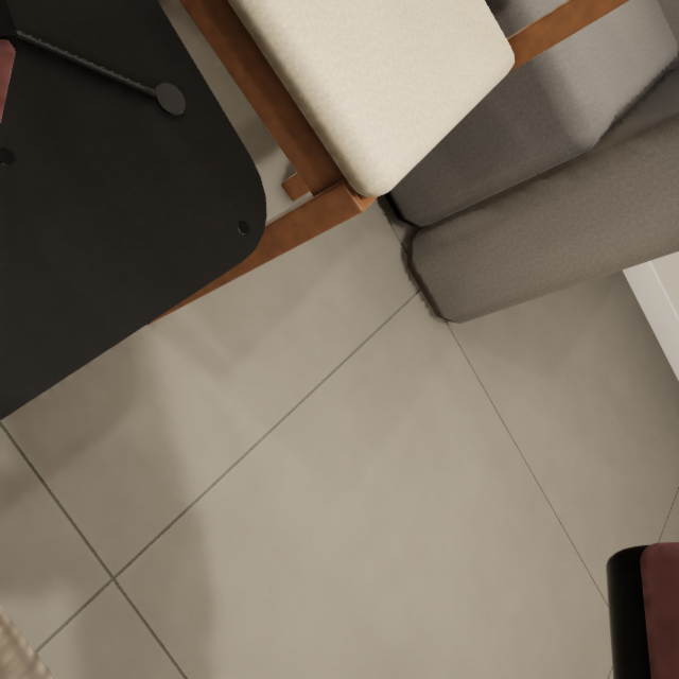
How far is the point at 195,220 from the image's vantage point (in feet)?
2.019

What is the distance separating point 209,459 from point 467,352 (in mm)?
658

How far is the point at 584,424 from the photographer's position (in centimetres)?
175.4

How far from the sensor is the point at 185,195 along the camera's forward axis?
614mm

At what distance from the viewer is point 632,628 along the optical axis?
10.9cm

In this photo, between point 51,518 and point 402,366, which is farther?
point 402,366

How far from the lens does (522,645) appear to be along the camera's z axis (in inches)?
55.25

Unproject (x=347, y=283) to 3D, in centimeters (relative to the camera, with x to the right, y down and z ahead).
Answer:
(1.4, -9.8, 132.5)

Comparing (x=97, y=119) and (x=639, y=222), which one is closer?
(x=97, y=119)

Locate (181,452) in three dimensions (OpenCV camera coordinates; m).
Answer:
(-0.214, 0.153, 1.018)

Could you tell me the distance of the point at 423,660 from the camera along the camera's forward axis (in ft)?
4.018

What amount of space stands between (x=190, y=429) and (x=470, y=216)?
2.037 ft

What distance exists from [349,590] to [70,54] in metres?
0.872

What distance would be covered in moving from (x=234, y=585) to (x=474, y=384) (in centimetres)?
68.1

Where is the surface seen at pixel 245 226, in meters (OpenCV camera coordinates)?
(-0.081, -0.098, 0.651)

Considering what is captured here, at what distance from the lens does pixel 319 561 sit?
1.131 m

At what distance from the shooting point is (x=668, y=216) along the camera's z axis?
1.102m

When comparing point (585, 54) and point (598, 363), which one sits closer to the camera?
point (585, 54)

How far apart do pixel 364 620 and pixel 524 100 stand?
840mm

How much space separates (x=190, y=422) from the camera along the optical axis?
1.039m

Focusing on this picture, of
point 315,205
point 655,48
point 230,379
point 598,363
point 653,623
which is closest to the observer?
point 653,623

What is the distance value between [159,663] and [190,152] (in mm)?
638

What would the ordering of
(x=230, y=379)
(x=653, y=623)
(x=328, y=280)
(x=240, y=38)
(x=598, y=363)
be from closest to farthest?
(x=653, y=623) < (x=240, y=38) < (x=230, y=379) < (x=328, y=280) < (x=598, y=363)
